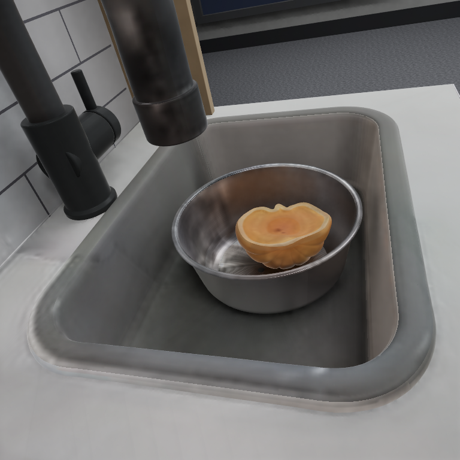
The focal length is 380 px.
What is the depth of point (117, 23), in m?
0.118
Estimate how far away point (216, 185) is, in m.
0.289
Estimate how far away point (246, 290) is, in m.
0.216
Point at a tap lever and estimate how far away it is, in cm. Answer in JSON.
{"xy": [88, 98], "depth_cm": 26.0}
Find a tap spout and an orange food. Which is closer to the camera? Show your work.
Tap spout: at (150, 24), depth ~ 11.6 cm
Orange food: at (277, 228), depth ~ 25.2 cm
Compare the depths: 11.6 < 25.2
Closer to the camera: tap spout
